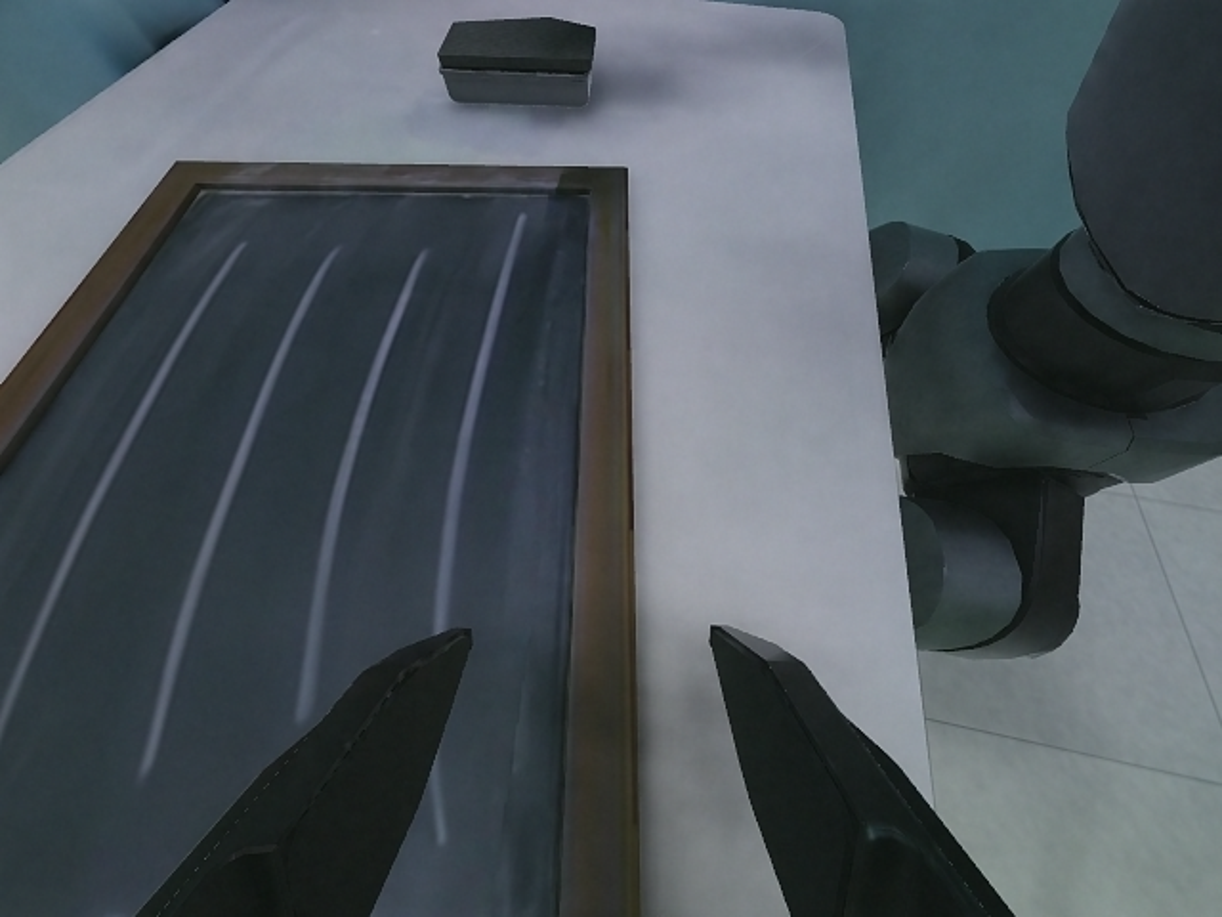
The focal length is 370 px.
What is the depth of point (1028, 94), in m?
0.376
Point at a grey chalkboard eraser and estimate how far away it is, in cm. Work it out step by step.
Location: (510, 48)
Edge pixels: (439, 62), (591, 62)
Span in pixels = 591 − 439 = 152 px
Physical span ≈ 10.8 cm
Depth = focal length × physical span / span in pixels = 370 × 10.8 / 152 = 26.3 cm
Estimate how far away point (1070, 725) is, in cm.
75.0
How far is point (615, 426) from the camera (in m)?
0.168
